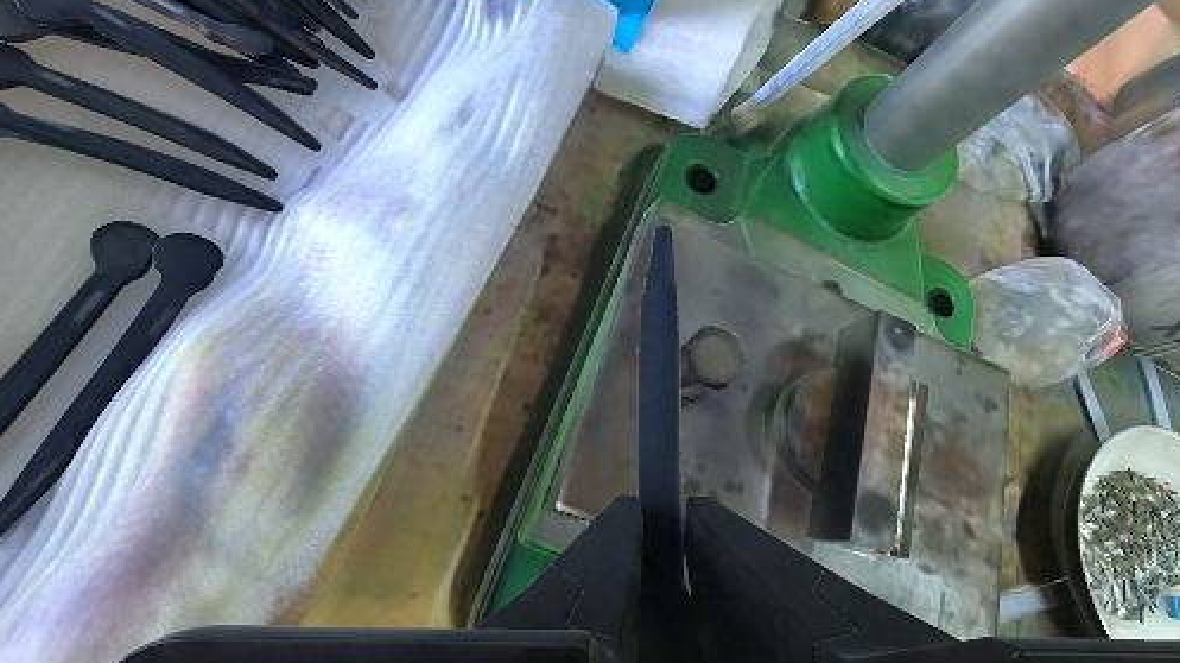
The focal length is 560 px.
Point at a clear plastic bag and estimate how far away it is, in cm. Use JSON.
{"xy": [1041, 324], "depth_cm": 25.0}
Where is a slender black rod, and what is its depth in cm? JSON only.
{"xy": [117, 250], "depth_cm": 17.4}
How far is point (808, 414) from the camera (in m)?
0.168
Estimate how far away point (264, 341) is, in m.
0.158
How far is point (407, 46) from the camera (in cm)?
22.8
